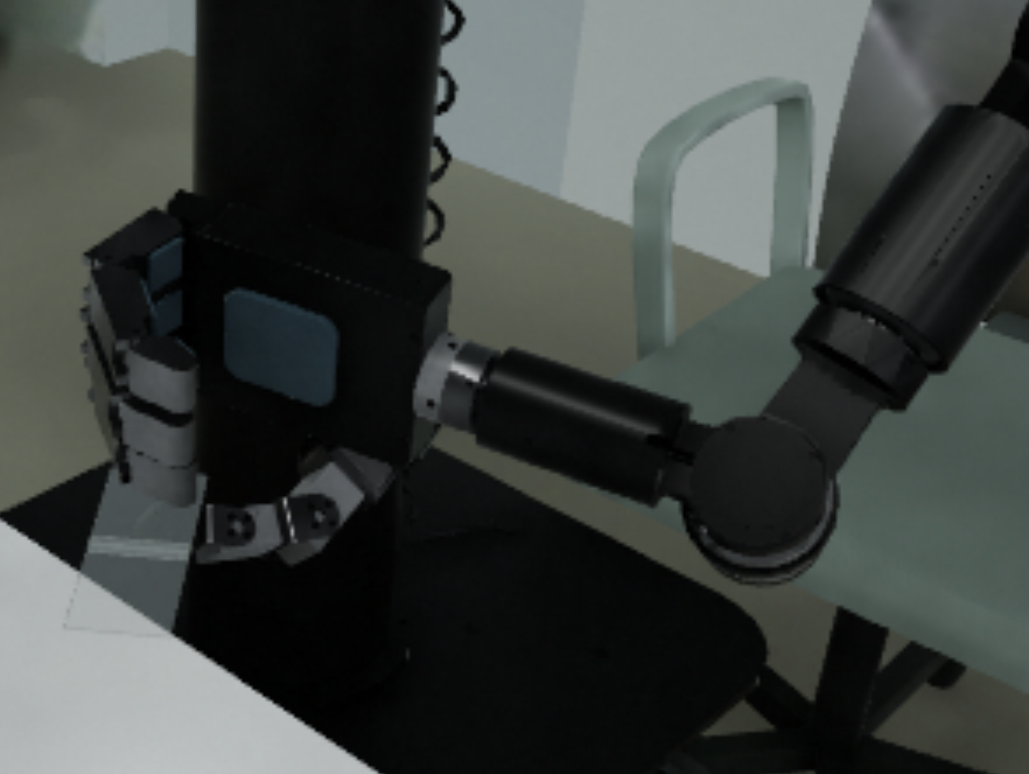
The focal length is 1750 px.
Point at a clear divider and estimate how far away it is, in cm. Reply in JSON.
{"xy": [113, 579], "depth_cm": 79.3}
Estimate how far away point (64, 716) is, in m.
0.765
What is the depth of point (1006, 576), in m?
1.338
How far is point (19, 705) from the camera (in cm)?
76.9
